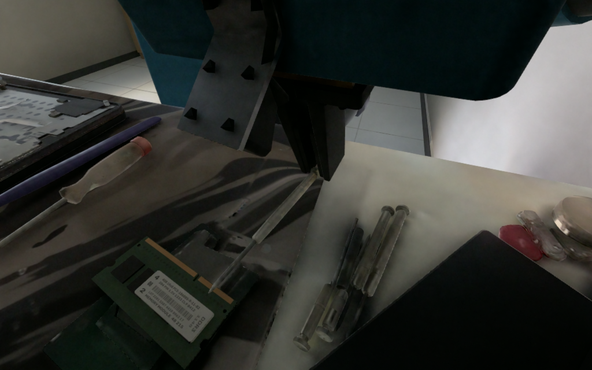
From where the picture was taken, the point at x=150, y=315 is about 108 millimeters away.
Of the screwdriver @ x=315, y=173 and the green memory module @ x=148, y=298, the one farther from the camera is the screwdriver.
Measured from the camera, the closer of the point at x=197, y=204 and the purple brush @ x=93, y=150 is the point at x=197, y=204.
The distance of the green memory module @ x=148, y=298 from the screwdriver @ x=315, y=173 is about 109 millimeters.
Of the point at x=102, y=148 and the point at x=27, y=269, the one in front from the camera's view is the point at x=27, y=269.
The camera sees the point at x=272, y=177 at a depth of 191 millimeters.
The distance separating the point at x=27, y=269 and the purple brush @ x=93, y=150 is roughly 99 millimeters.
